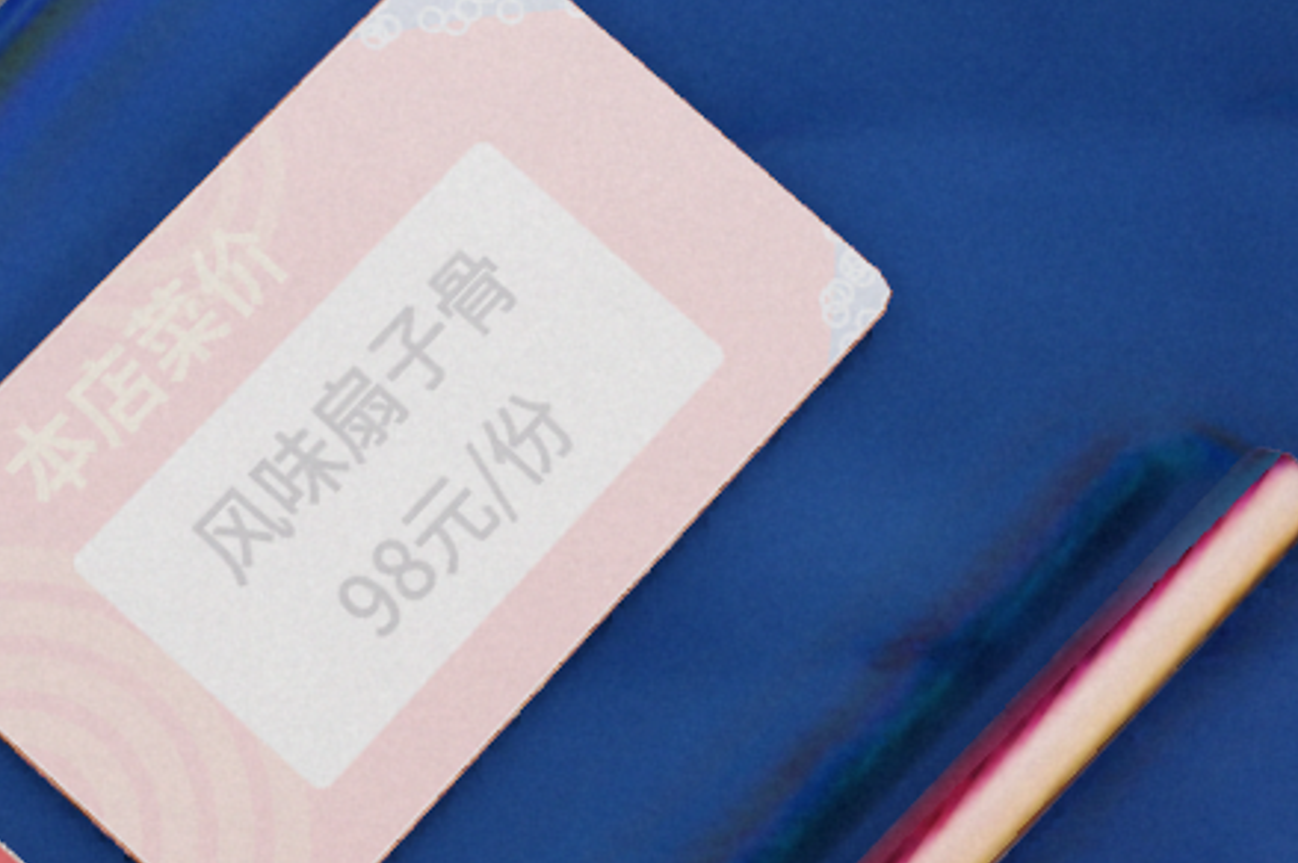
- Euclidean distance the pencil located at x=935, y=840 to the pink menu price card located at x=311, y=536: 6 cm
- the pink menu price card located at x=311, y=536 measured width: 6 cm
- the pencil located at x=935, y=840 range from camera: 37 cm
